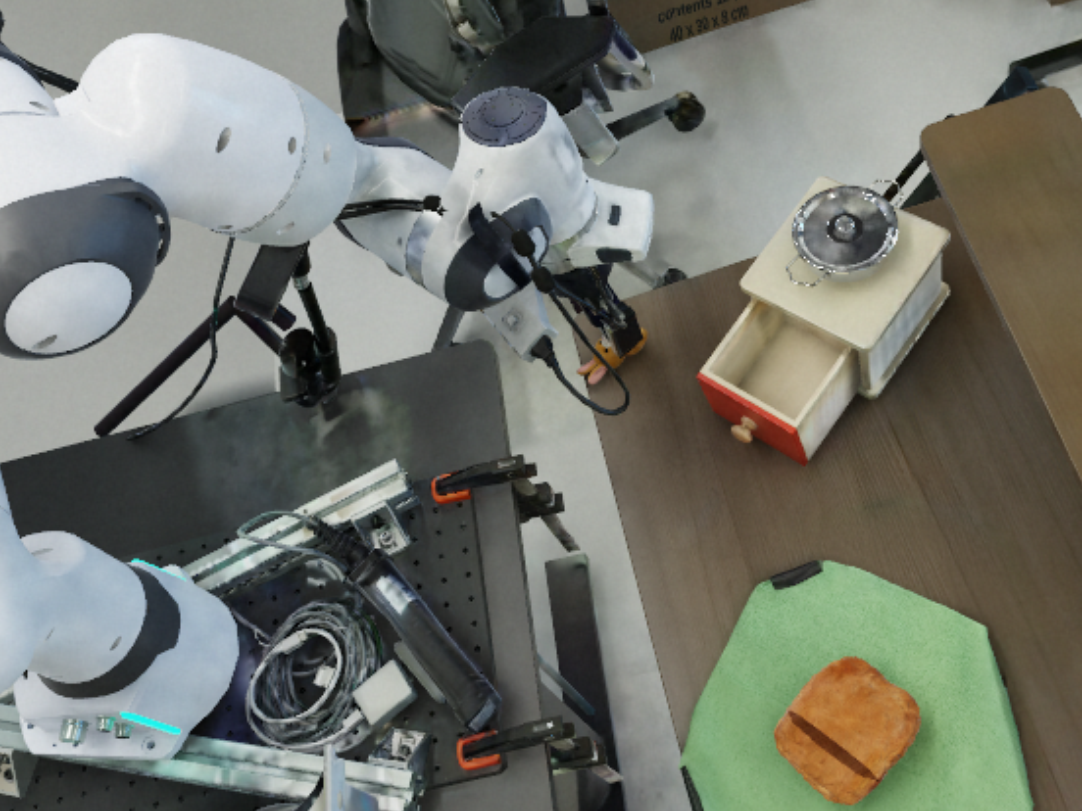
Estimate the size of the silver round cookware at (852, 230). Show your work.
True span ≈ 9.6 cm
Edges: (794, 230), (897, 230)
Span in pixels = 897 − 794 = 103 px
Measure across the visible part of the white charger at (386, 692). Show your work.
True span ≈ 5.2 cm
Edges: (363, 712), (407, 675)
Span in pixels = √((407 − 363)² + (712 − 675)²) = 57 px
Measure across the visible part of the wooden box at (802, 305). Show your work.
True span ≈ 18.4 cm
Edges: (749, 268), (895, 371)
Span in pixels = √((895 − 749)² + (371 − 268)²) = 179 px
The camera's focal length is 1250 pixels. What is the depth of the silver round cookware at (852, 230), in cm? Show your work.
Distance from the camera = focal length × true span / span in pixels = 1250 × 9.6 / 103 = 116.5 cm
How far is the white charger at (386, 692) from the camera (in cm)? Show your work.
Distance from the camera = focal length × true span / span in pixels = 1250 × 5.2 / 57 = 114.0 cm
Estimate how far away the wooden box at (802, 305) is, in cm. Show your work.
Distance from the camera = focal length × true span / span in pixels = 1250 × 18.4 / 179 = 128.5 cm
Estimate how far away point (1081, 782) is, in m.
1.048
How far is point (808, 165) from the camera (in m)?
2.287
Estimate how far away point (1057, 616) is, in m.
1.115
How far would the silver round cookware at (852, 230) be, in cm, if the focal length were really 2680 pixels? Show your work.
Distance from the camera = focal length × true span / span in pixels = 2680 × 9.6 / 103 = 249.8 cm
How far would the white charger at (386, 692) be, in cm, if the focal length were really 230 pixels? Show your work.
Distance from the camera = focal length × true span / span in pixels = 230 × 5.2 / 57 = 21.0 cm
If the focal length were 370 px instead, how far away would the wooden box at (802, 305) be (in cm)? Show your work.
Distance from the camera = focal length × true span / span in pixels = 370 × 18.4 / 179 = 38.0 cm
